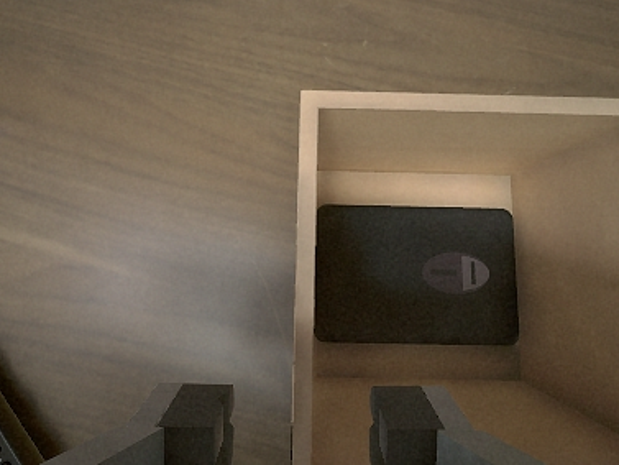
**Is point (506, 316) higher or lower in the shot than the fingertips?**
Higher.

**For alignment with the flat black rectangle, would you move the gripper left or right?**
Right.

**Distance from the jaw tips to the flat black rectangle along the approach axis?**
10.9 centimeters.

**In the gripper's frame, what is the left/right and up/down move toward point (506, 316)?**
Right: 9.7 centimeters / down: 1.5 centimeters.

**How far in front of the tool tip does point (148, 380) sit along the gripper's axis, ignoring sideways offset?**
10.8 centimeters.

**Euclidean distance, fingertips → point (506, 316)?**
14.5 centimeters.

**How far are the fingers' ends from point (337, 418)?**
6.6 centimeters.

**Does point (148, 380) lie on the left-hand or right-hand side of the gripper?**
Left.

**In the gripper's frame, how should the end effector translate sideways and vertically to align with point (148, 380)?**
Left: 7.6 centimeters / down: 4.7 centimeters.

